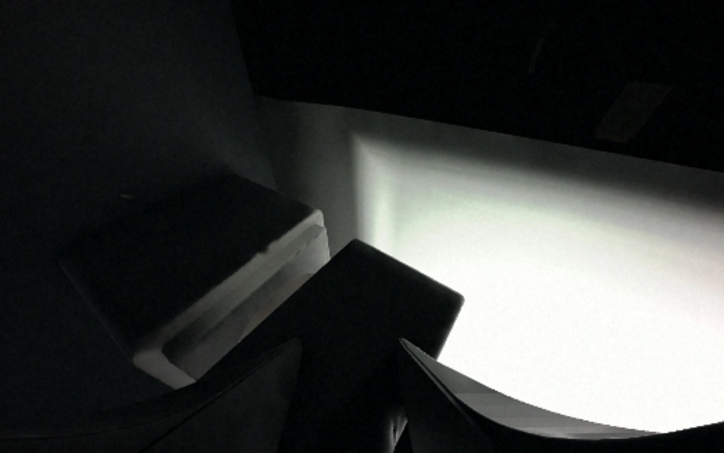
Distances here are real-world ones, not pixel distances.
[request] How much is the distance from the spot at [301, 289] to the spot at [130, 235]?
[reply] About 14.0 cm
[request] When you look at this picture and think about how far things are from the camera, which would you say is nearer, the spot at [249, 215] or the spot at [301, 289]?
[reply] The spot at [301, 289]
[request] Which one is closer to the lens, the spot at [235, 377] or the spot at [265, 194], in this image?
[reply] The spot at [235, 377]
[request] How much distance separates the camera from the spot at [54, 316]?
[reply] About 17.0 cm
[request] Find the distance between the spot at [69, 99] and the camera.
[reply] About 14.2 cm
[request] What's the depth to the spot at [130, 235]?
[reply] About 17.2 cm
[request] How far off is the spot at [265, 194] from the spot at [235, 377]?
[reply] About 17.4 cm
